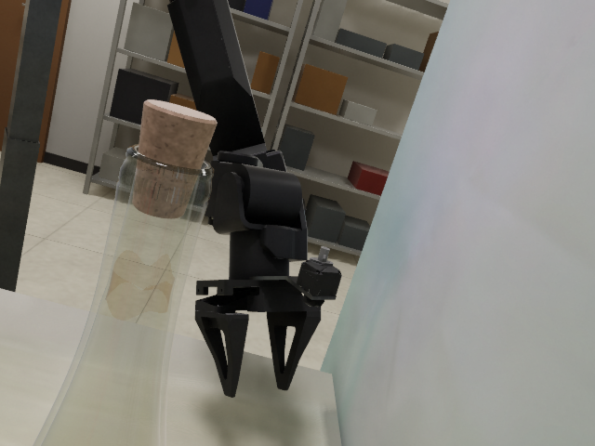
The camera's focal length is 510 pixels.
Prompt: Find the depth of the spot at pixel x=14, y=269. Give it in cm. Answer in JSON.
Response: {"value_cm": 85.7}

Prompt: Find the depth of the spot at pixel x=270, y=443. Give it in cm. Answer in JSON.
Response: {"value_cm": 51.3}

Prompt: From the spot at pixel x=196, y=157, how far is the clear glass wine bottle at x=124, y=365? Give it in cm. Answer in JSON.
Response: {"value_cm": 7.2}

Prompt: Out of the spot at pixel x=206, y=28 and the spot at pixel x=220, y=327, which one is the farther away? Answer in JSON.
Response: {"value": "spot at pixel x=206, y=28"}

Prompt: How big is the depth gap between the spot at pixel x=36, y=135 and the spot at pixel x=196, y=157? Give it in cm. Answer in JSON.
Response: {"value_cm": 64.3}

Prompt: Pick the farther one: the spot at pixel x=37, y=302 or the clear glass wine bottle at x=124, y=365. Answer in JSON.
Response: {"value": "spot at pixel x=37, y=302"}

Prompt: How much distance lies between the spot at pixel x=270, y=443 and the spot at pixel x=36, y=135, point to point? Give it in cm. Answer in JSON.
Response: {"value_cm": 59.9}

